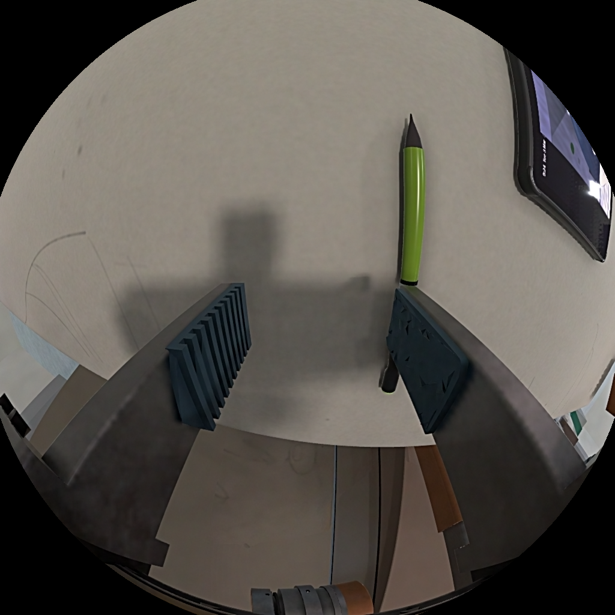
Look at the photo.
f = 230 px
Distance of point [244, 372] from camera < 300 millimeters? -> Yes
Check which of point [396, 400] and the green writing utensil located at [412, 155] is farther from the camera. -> point [396, 400]
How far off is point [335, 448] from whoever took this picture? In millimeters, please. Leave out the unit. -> 1108
